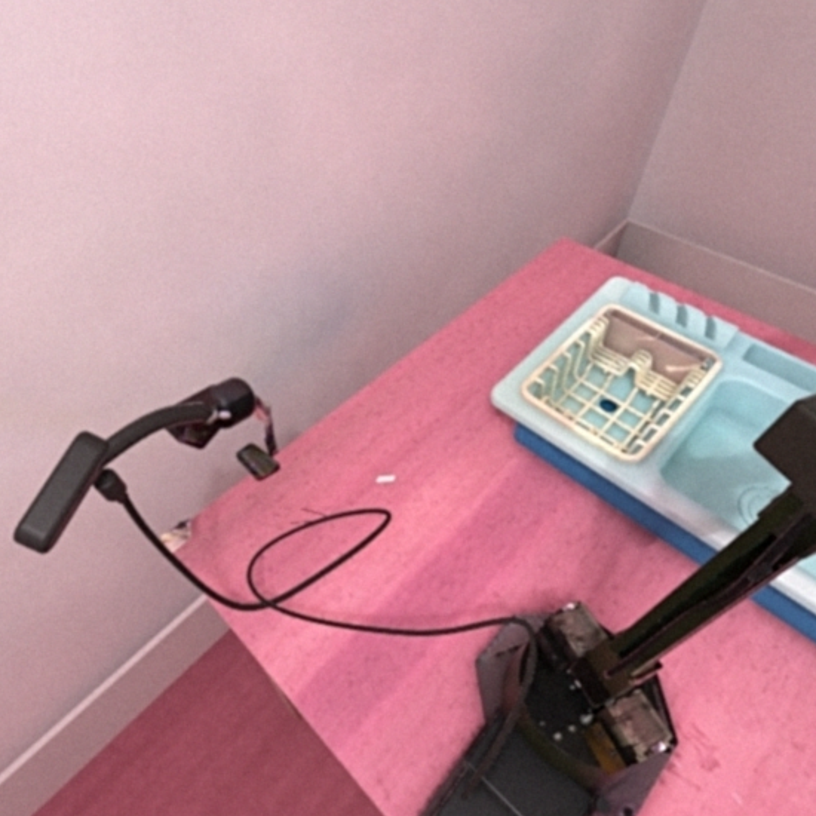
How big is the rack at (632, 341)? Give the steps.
Physical size: about 14.6 cm
Edge pixels: (571, 335), (674, 422)
Apparent size = sqrt((674 - 571)^2 + (422 - 335)^2) = 135 px
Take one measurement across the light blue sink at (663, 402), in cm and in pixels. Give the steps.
Physical size: about 25.7 cm
Edge pixels: (600, 498), (719, 319)
Apparent size = sqrt((719 - 600)^2 + (498 - 319)^2) = 215 px
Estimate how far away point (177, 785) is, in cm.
109.4
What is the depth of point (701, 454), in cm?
63.9
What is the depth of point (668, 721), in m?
0.477
